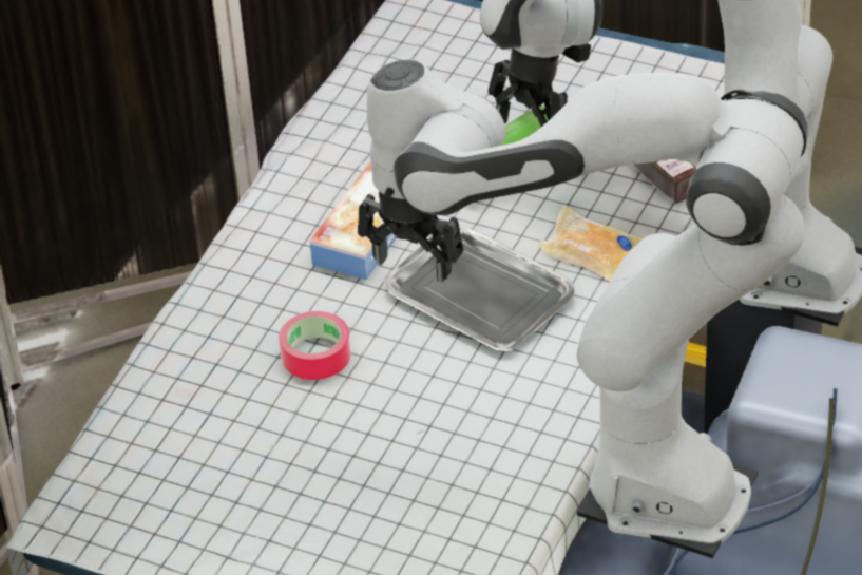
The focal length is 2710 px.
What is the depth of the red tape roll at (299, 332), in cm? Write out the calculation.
Actual size ≈ 10.2 cm
Edges: (280, 349), (350, 341)
Size in the image = √((350 - 280)² + (349 - 341)²) = 70 px
Distance = focal length · actual size / size in the image = 2710 · 10.2 / 70 = 394.9 cm
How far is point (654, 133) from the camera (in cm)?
327.6
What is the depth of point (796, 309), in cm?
403.7
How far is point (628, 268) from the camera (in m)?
3.55
